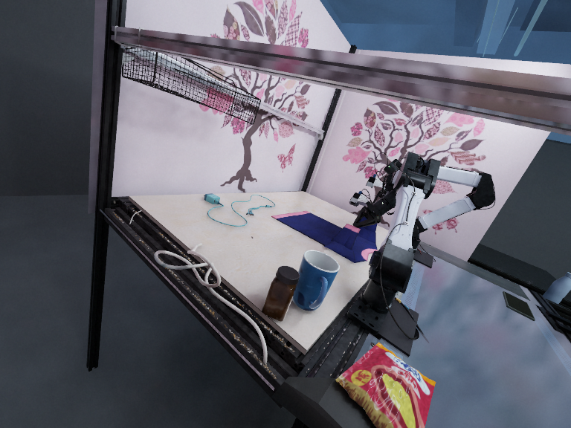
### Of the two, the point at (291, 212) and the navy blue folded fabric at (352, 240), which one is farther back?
point at (291, 212)

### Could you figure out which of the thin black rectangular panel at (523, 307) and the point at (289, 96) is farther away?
point at (289, 96)

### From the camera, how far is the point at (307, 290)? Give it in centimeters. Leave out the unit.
47

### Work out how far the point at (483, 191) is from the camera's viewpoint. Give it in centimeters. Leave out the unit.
87

